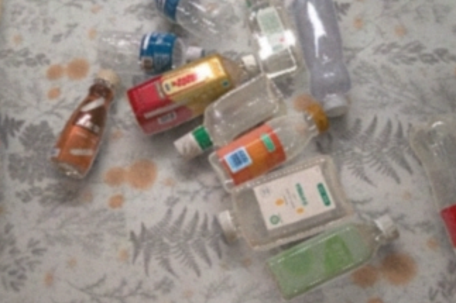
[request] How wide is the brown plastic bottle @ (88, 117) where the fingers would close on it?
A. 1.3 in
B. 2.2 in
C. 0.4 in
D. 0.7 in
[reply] B
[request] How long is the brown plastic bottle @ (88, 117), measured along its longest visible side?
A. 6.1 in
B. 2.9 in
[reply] A
